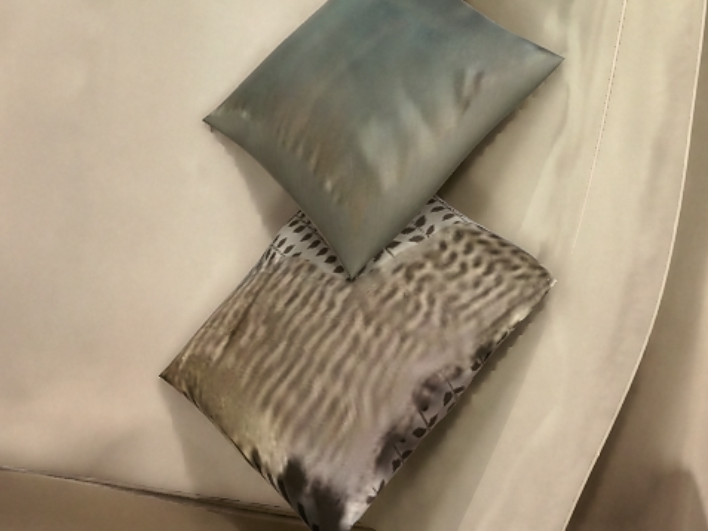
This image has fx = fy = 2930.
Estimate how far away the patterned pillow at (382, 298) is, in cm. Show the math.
Physical span ~ 39.1 cm
Edge pixels: (246, 462), (456, 210)
Span in pixels = sqrt((456 - 246)**2 + (462 - 210)**2) = 328 px
Depth = focal length * physical span / span in pixels = 2930 * 39.1 / 328 = 349.3 cm
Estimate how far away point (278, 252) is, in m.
3.608
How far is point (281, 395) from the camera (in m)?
3.483
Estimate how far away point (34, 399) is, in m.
3.620
